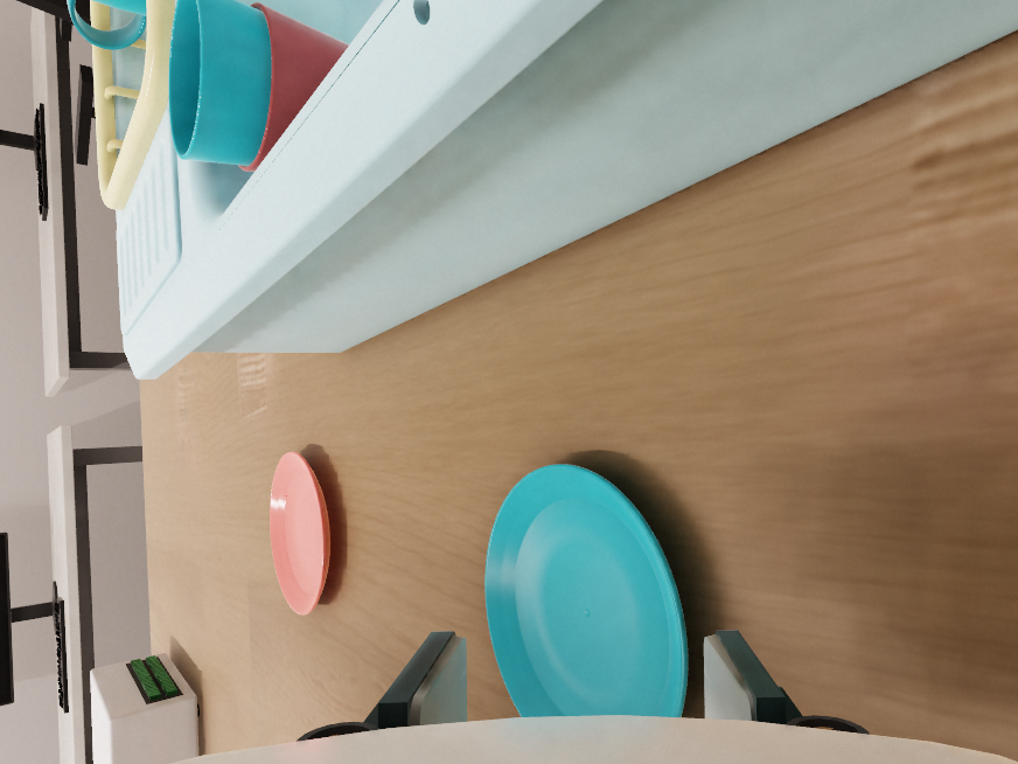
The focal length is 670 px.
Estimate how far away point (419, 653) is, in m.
0.128
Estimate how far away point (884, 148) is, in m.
0.148
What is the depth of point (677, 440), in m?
0.195
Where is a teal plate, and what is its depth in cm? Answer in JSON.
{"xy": [559, 592], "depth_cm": 23.3}
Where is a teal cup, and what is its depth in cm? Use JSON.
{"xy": [230, 40], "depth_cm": 15.8}
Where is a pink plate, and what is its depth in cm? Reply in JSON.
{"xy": [288, 532], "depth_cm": 44.2}
